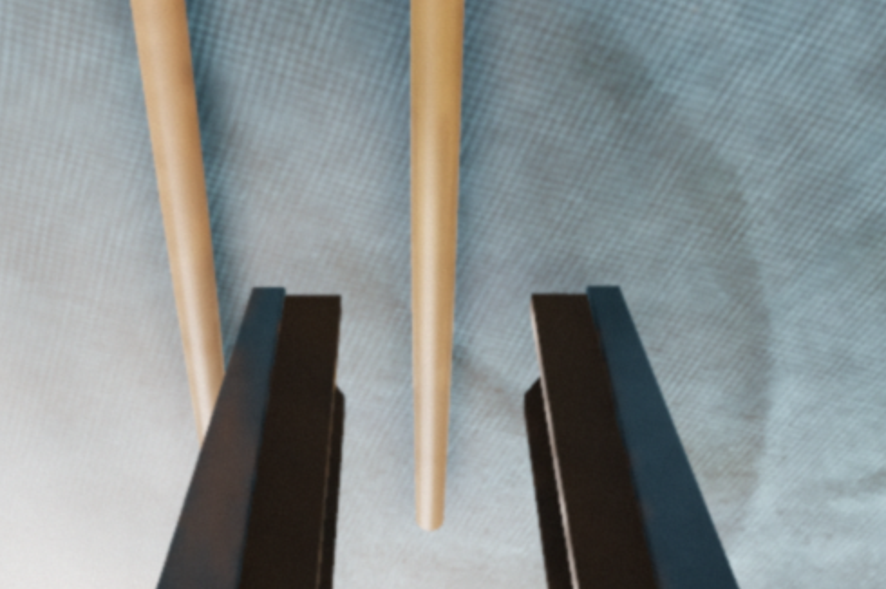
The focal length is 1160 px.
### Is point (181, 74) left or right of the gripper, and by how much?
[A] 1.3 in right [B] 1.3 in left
B

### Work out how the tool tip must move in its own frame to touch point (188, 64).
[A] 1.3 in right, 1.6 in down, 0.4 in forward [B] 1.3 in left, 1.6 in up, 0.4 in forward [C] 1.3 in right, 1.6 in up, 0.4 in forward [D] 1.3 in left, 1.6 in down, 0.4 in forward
B

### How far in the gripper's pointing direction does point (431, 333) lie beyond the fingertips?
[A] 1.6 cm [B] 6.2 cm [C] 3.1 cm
A

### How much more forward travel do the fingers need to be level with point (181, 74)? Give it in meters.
0.009 m

